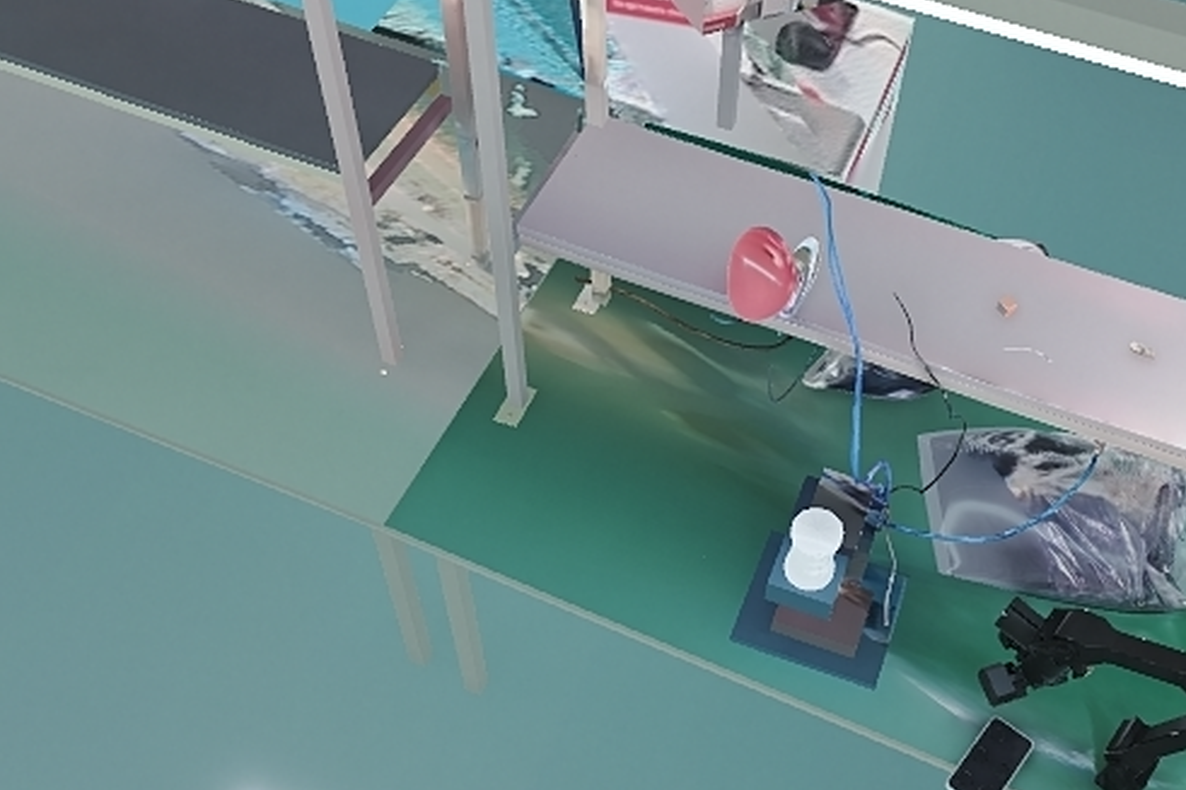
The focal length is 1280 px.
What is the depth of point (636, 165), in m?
2.229
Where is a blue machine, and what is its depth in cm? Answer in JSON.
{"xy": [791, 588], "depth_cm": 205.1}
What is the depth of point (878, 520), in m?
2.136
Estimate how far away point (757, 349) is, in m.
2.560
